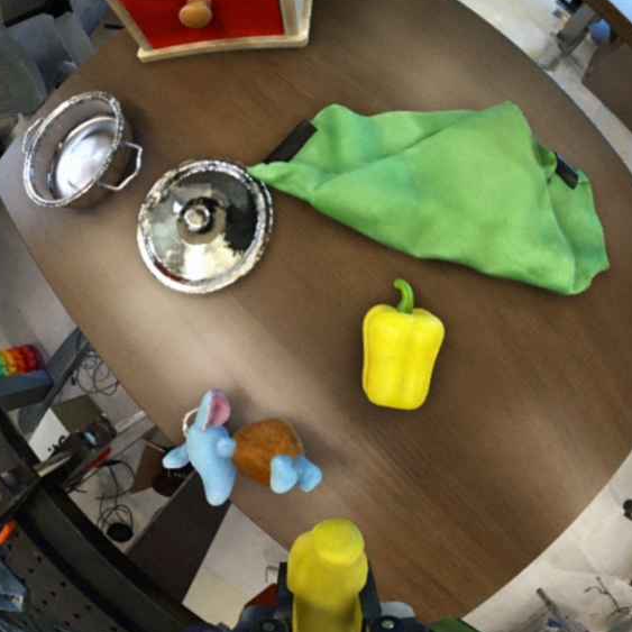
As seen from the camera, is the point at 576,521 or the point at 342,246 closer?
the point at 342,246

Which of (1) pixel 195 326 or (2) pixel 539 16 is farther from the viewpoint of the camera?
(2) pixel 539 16

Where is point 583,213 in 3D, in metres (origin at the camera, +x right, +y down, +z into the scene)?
(0.213, -0.084, 0.223)

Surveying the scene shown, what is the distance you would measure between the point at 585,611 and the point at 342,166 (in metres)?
2.007

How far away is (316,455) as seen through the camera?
22.9 cm

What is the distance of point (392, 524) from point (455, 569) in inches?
3.10

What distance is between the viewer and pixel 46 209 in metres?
0.236

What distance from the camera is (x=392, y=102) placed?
0.762 feet

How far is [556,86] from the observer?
23.0 cm

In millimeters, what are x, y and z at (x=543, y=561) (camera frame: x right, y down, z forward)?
(846, 891, 909)

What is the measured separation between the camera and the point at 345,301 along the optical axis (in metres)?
0.230

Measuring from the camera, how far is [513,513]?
0.225m

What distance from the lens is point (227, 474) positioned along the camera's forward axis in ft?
0.639

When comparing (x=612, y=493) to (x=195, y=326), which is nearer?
(x=195, y=326)

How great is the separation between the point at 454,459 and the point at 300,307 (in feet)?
0.499

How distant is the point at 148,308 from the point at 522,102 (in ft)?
1.112

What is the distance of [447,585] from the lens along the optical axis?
0.225 meters

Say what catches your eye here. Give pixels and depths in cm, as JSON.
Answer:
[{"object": "green cloth", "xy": [434, 164], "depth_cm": 22.2}, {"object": "yellow pepper", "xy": [391, 373], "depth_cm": 19.1}, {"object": "yellow banana", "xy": [335, 547], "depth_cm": 8.4}, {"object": "plush toy", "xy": [207, 441], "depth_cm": 19.7}, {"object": "metal pot lid", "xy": [183, 248], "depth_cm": 23.0}]
